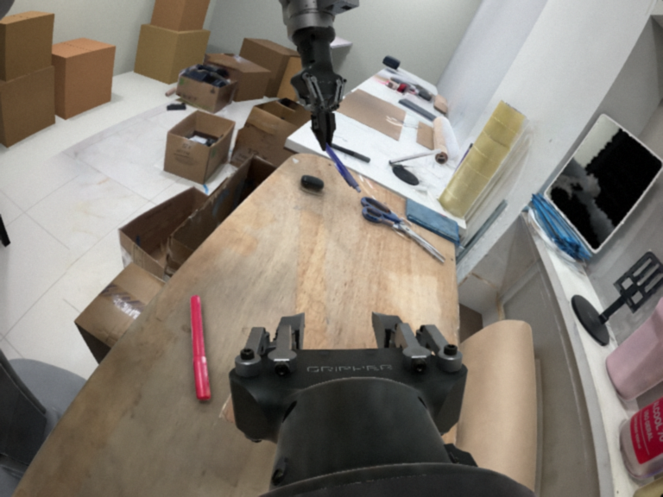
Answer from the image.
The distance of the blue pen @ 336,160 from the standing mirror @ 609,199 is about 474 millimeters.
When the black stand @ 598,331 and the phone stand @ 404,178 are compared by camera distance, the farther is the phone stand.
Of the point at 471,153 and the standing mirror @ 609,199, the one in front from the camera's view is the standing mirror @ 609,199.
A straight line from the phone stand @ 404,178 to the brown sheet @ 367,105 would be 627 millimeters long.
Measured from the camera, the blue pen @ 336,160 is 478 millimeters away.
